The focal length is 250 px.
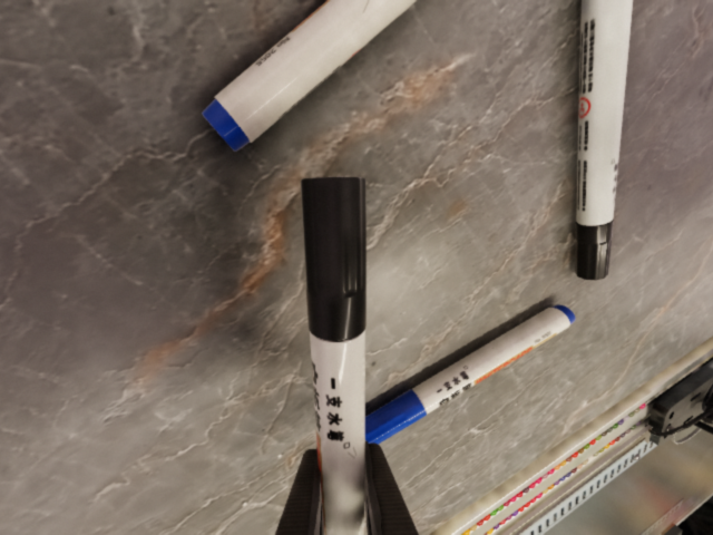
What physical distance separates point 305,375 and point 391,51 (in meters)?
0.132

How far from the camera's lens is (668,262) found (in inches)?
7.83

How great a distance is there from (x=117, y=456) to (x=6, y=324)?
0.215ft

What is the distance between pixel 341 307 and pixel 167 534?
0.165 meters

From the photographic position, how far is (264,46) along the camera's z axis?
0.240ft

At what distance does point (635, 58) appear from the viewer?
0.126 meters

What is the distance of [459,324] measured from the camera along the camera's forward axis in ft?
0.466

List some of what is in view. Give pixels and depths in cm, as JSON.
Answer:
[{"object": "blue pen cap", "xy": [384, 425], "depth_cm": 12.9}, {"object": "white pen", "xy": [332, 368], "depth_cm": 5.7}]

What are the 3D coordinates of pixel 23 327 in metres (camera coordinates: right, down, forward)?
(-0.106, 0.019, 0.072)

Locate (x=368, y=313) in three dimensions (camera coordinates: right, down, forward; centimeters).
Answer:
(0.4, 2.1, 11.8)

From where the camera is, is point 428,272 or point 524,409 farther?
point 524,409

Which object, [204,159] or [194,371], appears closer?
[204,159]

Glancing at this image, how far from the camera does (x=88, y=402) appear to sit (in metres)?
0.086

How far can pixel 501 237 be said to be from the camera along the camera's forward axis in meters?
0.132

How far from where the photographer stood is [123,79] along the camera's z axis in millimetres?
64

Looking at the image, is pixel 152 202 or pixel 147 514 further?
pixel 147 514

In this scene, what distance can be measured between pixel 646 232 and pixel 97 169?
28.2 cm

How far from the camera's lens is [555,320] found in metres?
0.152
